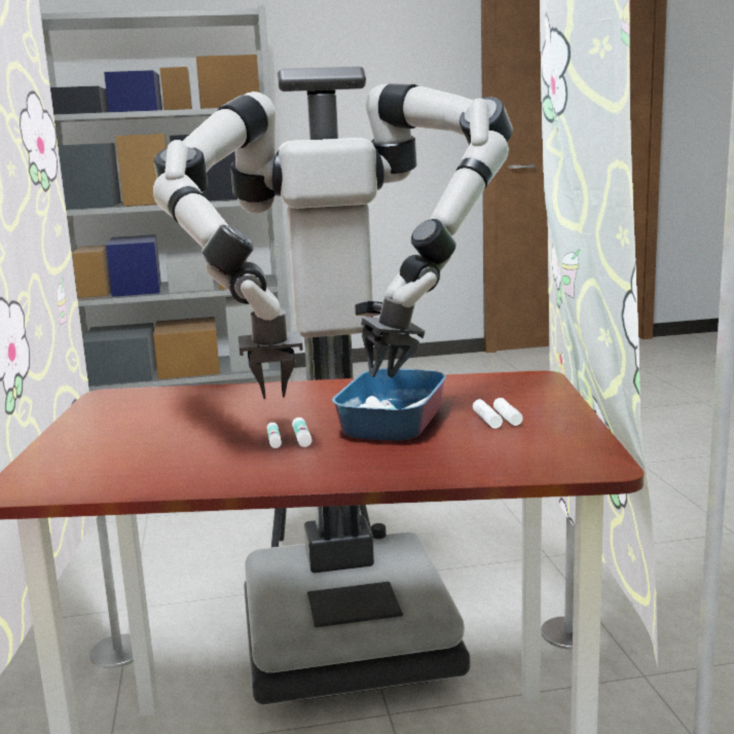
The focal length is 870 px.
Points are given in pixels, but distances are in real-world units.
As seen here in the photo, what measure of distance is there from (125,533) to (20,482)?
0.512 meters

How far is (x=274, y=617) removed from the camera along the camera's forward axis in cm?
195.5

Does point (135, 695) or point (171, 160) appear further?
point (135, 695)

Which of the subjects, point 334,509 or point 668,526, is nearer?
point 334,509

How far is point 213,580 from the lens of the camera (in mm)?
2535

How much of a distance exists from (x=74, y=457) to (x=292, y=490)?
1.359 ft

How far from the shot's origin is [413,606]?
197.7 cm

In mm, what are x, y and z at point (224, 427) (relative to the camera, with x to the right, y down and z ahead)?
(-256, 108, 1565)

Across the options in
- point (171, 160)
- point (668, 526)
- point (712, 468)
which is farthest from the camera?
point (668, 526)

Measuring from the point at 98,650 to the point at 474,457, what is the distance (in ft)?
4.290

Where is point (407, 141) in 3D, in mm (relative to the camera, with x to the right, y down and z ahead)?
(84, -469, 1809)

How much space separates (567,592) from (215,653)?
0.888 metres

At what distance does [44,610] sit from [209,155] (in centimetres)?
82.6

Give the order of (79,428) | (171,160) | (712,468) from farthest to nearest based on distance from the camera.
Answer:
(79,428), (171,160), (712,468)

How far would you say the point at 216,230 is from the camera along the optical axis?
134.4cm

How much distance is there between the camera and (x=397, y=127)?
1.793 meters

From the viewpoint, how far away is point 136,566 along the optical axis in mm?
1853

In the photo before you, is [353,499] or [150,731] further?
[150,731]

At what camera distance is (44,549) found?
4.397ft

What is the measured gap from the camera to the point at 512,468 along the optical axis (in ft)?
4.338

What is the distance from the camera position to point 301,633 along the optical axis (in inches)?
74.50

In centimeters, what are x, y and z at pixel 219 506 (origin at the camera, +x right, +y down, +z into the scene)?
(-21.4, 20.2, 126.3)

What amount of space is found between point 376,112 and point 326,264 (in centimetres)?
32.8
